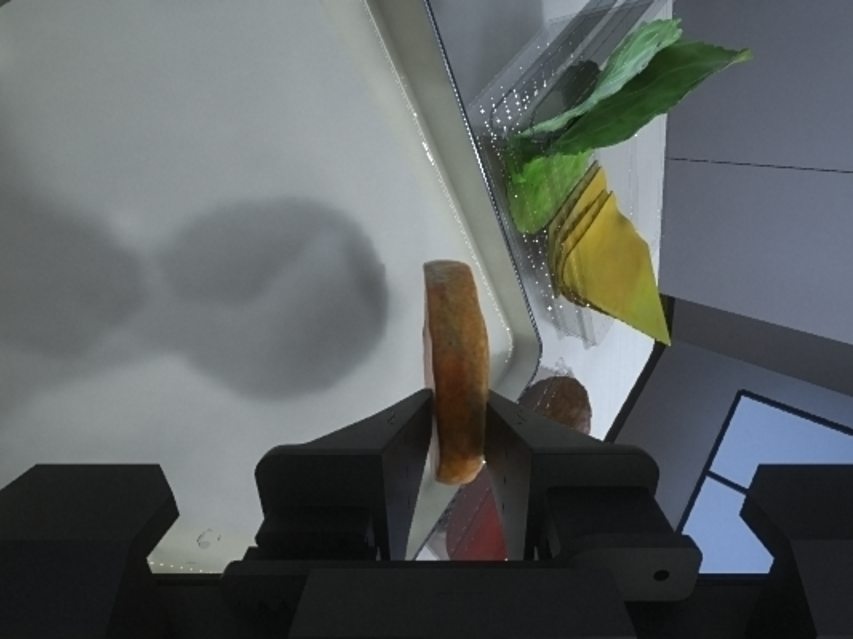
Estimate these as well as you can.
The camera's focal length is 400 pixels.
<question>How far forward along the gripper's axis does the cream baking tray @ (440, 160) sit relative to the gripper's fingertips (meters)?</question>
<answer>To be level with the cream baking tray @ (440, 160), the gripper must still advance 0.105 meters.</answer>
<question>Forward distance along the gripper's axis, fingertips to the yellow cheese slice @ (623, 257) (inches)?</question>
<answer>Projected onto the approach axis, the distance from the fingertips to the yellow cheese slice @ (623, 257) comes to 7.7 inches.</answer>
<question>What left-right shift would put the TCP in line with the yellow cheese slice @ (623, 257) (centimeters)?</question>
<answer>The lateral move that lines the hand up with the yellow cheese slice @ (623, 257) is 14.2 centimeters to the right.</answer>
